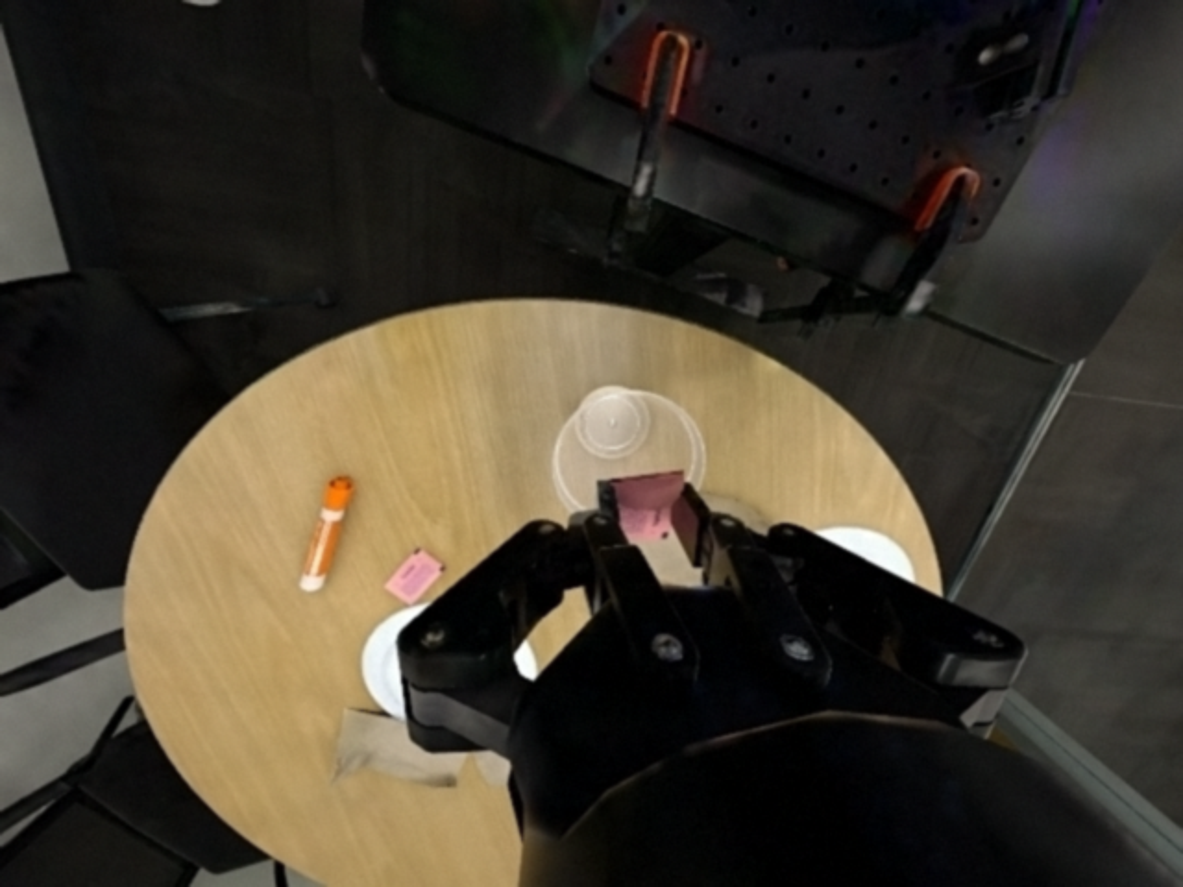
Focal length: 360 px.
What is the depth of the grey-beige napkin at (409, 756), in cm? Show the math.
Real span ≈ 14.4 cm
Opposite edges: (336, 746), (461, 764)
Apparent span = √((461 − 336)² + (764 − 746)²) = 126 px
Distance = focal length × real span ÷ apparent span = 360 × 14.4 ÷ 126 = 41.1 cm
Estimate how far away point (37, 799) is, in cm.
63.5
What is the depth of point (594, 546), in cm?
10.9
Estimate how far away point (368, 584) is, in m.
0.36
